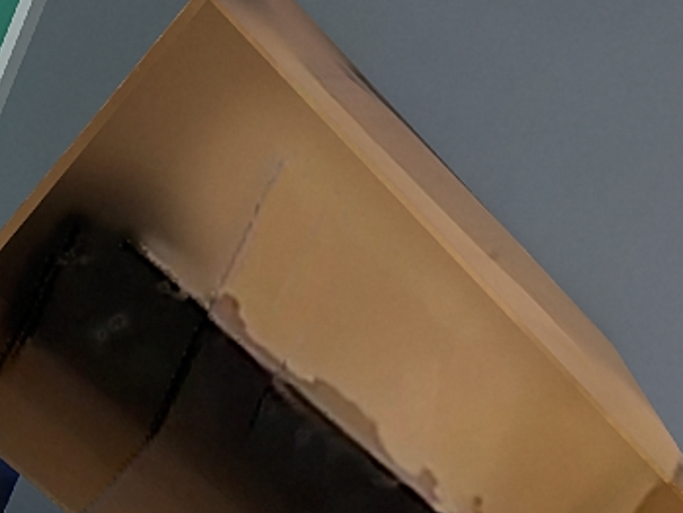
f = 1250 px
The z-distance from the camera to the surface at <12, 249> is 0.851 m.
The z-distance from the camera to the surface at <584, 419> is 0.903 m.
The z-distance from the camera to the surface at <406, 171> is 0.770 m.
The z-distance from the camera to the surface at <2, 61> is 0.278 m.
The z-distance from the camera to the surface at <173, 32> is 0.646 m.
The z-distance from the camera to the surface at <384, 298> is 0.870 m.
